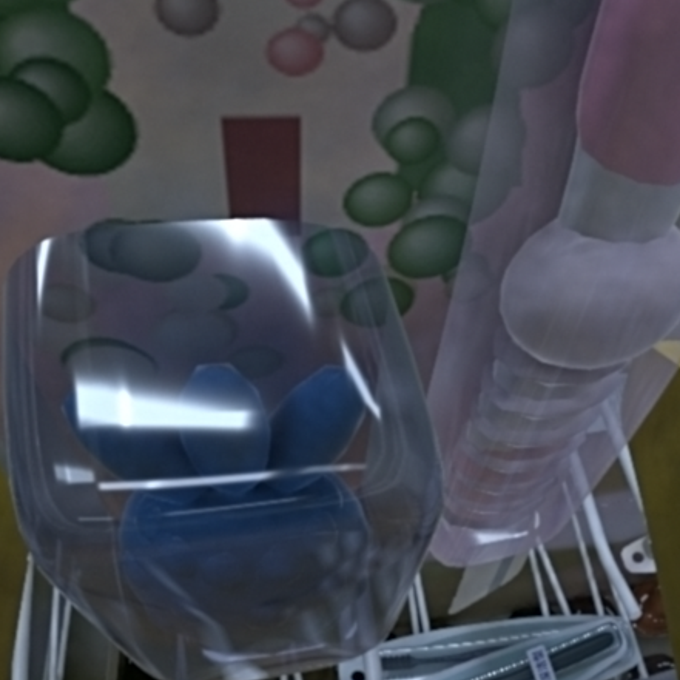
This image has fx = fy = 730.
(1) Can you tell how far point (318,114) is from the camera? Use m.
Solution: 0.048 metres
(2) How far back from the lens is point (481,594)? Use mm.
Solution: 443 millimetres
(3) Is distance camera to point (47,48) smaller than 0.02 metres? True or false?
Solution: false
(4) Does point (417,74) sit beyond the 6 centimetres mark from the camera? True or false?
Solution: false
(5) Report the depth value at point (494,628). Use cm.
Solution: 51.6 centimetres
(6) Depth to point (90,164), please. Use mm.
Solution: 47 millimetres
